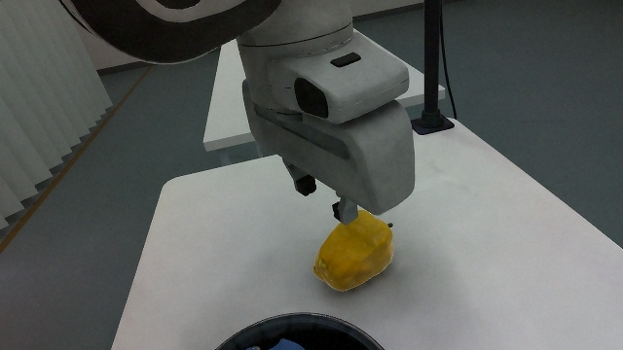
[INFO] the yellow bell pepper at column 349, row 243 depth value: 0.425 m
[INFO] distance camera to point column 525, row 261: 0.437 m
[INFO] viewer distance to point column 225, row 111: 1.021 m
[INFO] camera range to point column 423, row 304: 0.410 m
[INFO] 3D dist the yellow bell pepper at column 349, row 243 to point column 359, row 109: 0.231 m
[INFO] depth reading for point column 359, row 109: 0.228 m
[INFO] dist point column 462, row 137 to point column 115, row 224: 1.895 m
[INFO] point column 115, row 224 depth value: 1.994 m
